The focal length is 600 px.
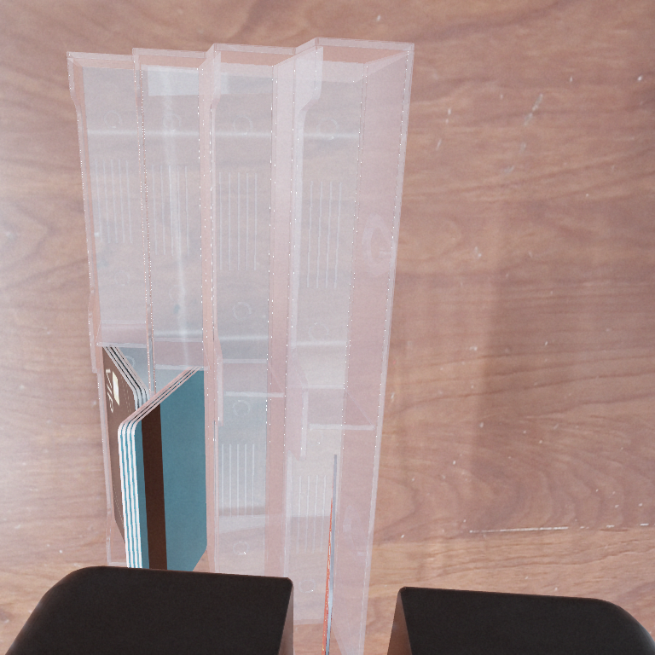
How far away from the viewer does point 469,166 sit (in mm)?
247

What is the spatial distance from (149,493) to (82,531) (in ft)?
0.346

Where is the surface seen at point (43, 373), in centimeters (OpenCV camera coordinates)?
(-12.1, 2.0, 25.5)

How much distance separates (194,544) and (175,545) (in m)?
0.021

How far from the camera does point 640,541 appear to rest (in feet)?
1.047

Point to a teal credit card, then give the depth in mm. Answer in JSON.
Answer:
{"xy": [130, 444], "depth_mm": 186}

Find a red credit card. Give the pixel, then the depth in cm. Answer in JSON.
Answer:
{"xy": [327, 622], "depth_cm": 11.5}

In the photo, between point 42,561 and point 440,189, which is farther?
point 42,561

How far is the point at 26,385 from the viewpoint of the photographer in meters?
0.255

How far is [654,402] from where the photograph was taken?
0.960 feet

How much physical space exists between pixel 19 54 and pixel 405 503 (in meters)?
0.252

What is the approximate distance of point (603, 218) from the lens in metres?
0.260

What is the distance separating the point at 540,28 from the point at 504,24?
1.5 centimetres

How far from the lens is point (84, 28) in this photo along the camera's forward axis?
216 mm

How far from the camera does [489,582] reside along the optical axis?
0.316 m

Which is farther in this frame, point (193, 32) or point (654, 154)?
point (654, 154)

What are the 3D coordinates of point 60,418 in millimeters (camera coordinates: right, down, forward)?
(-117, 40, 262)

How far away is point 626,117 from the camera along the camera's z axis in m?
0.248

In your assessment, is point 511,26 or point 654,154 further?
point 654,154
